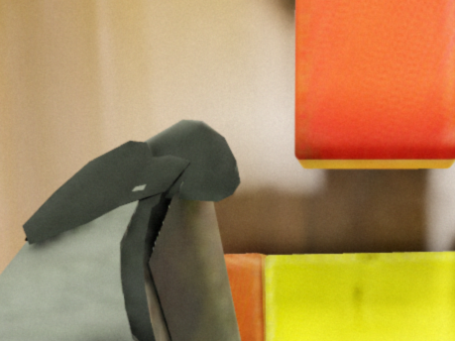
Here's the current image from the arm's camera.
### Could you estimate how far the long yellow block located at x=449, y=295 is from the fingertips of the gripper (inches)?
The fingertips are 1.9in from the long yellow block located at x=449, y=295.

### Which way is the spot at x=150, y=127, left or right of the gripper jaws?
Left.

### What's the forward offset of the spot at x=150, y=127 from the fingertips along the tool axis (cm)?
It's 5.9cm.

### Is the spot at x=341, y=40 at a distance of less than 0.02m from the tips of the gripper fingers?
No

